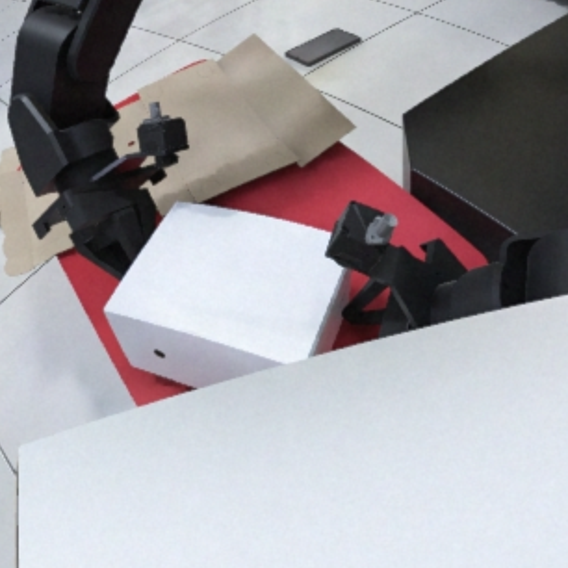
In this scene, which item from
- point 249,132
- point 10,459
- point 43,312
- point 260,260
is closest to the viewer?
point 260,260

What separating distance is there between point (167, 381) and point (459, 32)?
1.04 m

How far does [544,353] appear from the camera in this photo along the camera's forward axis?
90 mm

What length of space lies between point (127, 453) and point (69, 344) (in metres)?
0.69

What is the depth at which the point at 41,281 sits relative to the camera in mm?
811

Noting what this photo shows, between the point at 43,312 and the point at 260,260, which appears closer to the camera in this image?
the point at 260,260

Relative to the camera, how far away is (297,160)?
1.689 feet

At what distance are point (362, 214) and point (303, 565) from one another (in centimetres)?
21.3

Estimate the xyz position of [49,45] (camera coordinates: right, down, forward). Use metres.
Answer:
(-0.166, -0.181, 0.343)

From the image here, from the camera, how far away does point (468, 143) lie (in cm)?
48.4

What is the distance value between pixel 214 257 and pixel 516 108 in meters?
0.36

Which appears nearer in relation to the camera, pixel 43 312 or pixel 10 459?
pixel 10 459

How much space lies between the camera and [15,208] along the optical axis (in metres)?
0.57

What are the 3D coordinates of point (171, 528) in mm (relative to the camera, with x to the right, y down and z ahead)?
(-18, 40, 80)

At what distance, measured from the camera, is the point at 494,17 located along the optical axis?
1.11 metres

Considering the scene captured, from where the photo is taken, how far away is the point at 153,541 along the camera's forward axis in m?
0.08

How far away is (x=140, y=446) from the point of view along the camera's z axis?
0.298ft
